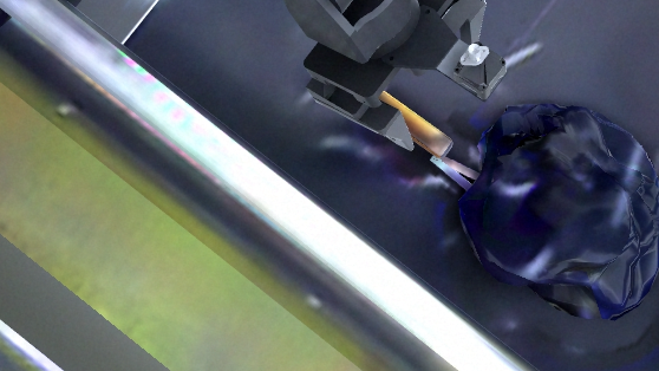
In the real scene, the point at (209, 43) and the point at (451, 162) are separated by 0.19 m, point to point.
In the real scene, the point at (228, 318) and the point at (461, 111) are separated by 0.26 m, point to point.
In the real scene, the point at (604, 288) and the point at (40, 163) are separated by 0.40 m, point to point.
